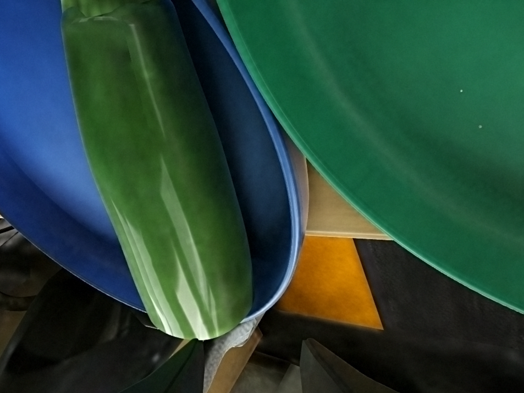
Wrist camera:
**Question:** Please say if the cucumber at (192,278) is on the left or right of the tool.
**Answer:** left

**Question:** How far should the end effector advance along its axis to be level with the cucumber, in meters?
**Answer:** ~0.025 m

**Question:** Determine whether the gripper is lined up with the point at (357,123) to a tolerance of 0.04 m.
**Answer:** no

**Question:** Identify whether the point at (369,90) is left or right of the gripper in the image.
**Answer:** right

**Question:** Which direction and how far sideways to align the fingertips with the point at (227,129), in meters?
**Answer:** 0.007 m to the left

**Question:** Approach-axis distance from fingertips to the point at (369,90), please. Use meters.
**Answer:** ~0.031 m

